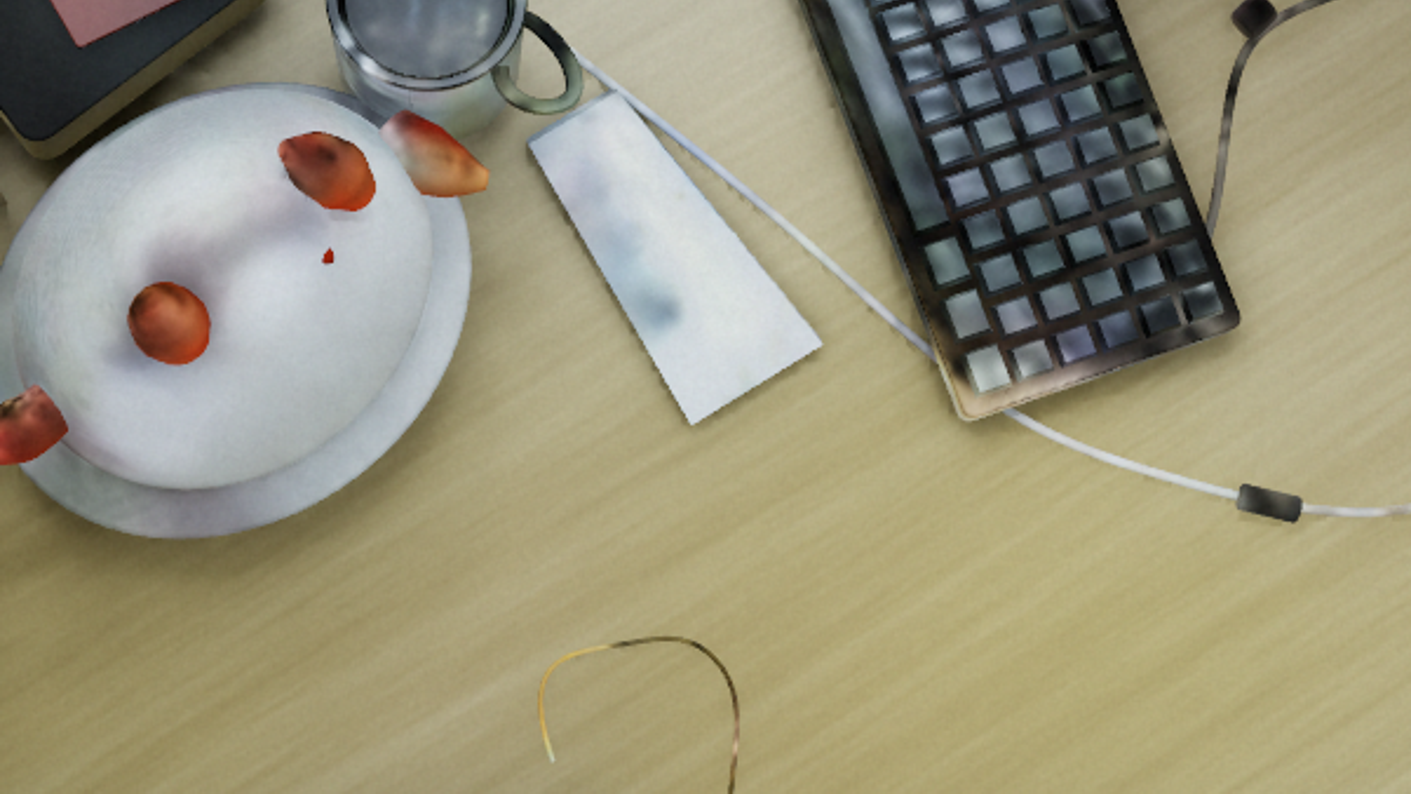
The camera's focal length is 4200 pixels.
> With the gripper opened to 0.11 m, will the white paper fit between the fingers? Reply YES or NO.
YES
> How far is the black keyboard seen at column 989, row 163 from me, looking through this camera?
1.81 m.
